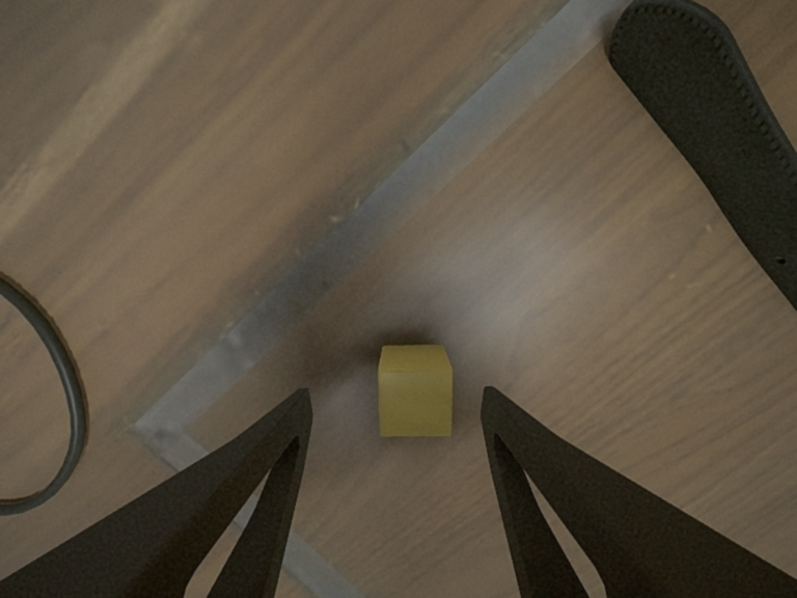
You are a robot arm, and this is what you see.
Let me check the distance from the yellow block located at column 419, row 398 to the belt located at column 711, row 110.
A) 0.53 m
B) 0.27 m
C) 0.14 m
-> C)
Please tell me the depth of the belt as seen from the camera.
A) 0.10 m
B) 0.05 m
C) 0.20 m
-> A)
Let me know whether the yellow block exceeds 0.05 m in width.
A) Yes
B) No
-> B)
